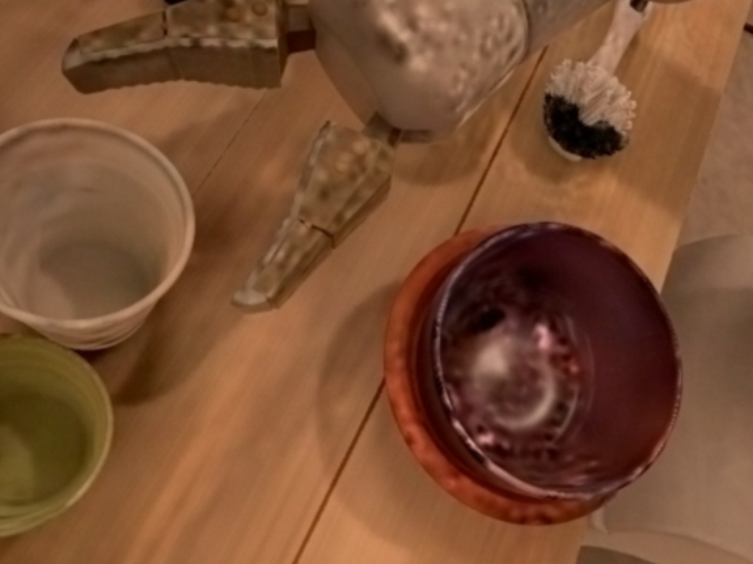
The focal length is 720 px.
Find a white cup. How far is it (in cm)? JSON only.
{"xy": [88, 208], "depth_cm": 35.1}
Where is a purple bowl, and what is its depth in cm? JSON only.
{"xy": [524, 327], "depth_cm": 43.9}
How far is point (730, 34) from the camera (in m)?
0.638
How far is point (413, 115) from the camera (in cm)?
31.3
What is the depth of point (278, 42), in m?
0.312
